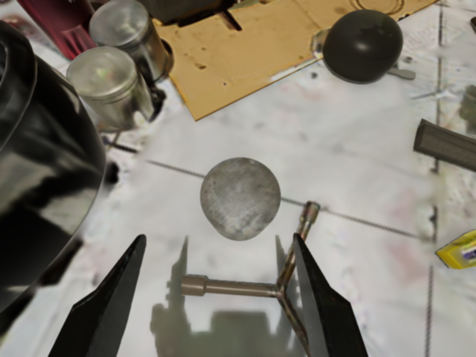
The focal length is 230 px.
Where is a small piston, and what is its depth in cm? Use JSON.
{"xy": [119, 79], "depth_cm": 18.6}
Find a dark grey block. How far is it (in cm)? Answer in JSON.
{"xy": [457, 144], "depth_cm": 21.1}
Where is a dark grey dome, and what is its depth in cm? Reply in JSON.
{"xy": [356, 44], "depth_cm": 22.0}
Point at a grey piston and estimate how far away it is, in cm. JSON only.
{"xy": [249, 199], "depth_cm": 14.5}
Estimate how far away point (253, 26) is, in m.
0.270
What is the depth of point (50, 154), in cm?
13.3
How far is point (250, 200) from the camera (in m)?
0.145
